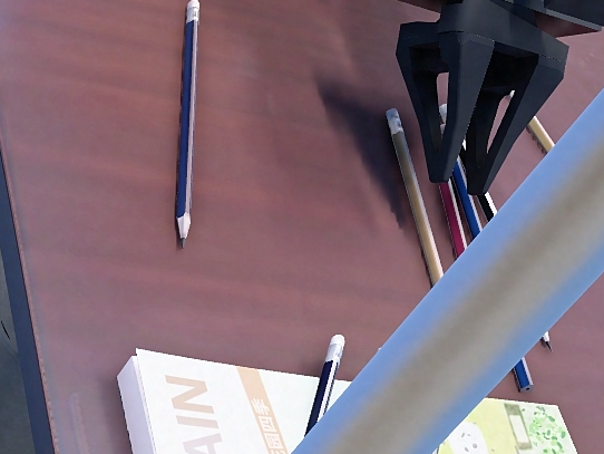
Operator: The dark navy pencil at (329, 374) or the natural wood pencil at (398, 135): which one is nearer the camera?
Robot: It looks like the dark navy pencil is nearer.
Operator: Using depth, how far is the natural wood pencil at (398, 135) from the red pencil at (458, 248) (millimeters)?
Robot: Estimated: 79 millimeters.
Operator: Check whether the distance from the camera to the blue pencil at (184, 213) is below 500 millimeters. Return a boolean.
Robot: False
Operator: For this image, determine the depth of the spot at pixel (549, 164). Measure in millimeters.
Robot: Close to 356 millimeters.
